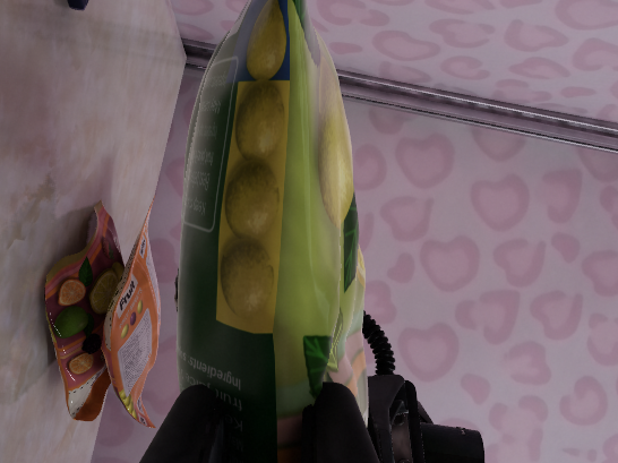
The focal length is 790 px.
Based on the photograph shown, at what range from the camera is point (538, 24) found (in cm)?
75.3

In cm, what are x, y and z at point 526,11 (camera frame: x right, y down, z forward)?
(20.2, -20.4, 73.4)

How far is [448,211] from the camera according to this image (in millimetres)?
958

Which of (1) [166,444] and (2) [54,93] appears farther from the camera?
(2) [54,93]

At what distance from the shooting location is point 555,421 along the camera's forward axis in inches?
36.46

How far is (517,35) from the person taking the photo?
0.78m

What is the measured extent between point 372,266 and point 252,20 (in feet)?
2.82

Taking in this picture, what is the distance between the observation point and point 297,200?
0.09m

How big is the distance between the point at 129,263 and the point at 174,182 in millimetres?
333

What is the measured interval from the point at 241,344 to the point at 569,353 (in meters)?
0.91

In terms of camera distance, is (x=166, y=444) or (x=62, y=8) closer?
(x=166, y=444)

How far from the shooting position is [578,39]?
2.518ft

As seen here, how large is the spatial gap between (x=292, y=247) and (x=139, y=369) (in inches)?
22.95

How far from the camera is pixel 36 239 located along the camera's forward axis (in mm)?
533

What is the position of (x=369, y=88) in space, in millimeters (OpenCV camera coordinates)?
(72, -170, 940)

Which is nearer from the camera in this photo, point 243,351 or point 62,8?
point 243,351

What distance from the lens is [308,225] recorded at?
0.301 ft
